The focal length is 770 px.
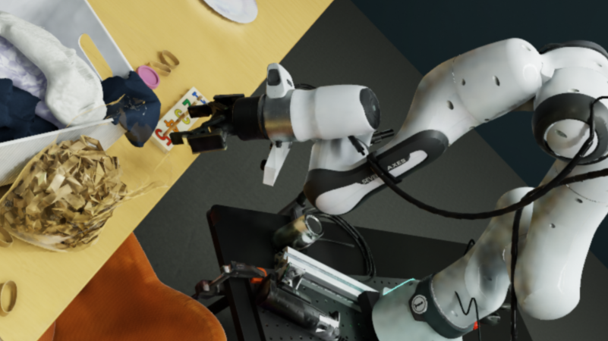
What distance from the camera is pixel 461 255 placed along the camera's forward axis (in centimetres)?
203.0

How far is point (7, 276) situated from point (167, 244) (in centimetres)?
130.6

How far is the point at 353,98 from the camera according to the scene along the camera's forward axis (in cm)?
121.7

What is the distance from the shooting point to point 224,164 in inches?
110.95

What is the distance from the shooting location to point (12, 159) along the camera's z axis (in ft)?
3.582

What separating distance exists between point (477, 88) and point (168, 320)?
0.662 meters

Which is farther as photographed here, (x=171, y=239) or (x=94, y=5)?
(x=171, y=239)

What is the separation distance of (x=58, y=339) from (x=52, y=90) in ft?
1.886

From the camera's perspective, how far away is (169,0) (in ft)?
5.833

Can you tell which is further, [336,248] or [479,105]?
[336,248]

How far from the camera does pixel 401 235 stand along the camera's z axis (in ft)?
6.186

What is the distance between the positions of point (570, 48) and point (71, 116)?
74.0cm

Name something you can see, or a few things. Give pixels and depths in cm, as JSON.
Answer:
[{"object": "black cylindrical handle", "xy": [279, 297], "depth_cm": 137.2}, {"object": "metal cup", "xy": [303, 226], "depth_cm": 148.9}]

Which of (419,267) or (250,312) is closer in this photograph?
(250,312)

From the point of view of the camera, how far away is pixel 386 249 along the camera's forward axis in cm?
180.4

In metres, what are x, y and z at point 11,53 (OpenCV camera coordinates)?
(-0.431, -0.173, 1.132)

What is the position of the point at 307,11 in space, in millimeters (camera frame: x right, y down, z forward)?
(11, -461, 2234)

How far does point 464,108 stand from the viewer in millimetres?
1141
